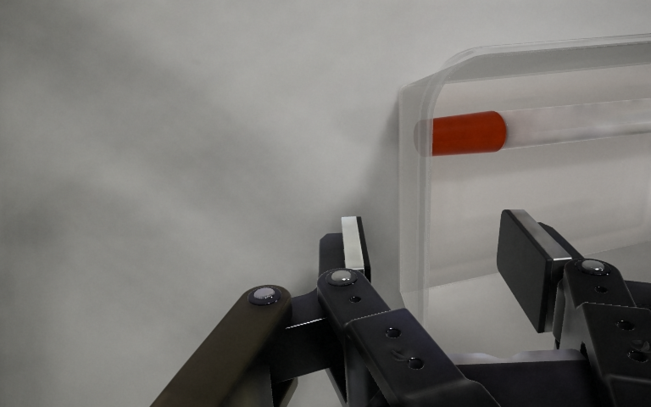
The fingertips would draw even with the red-capped clear cylinder @ 486,124 after a forward move of 0.03 meters.
Moving straight along its axis, the tool tip reaches the level of the point at 164,180 after 0.01 meters.
The arm's lateral step to align the jaws with the point at 172,354 is 0.09 meters to the left.
For the fingers to line up with the point at 367,193, the hand should shift 0.02 meters to the left.
